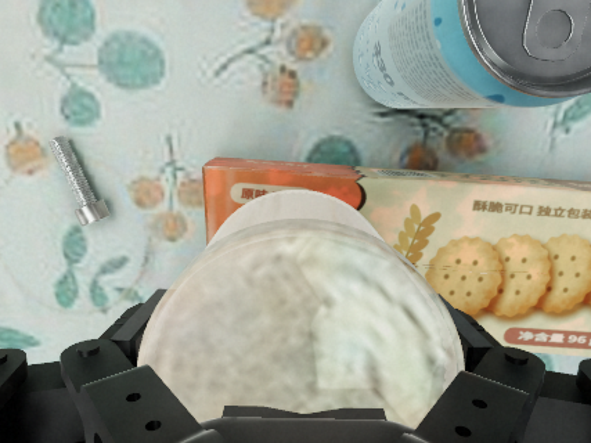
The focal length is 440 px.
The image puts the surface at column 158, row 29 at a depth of 23.5 centimeters.
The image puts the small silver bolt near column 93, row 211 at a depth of 24.2 centimeters.
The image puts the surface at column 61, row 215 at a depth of 25.8 centimeters.
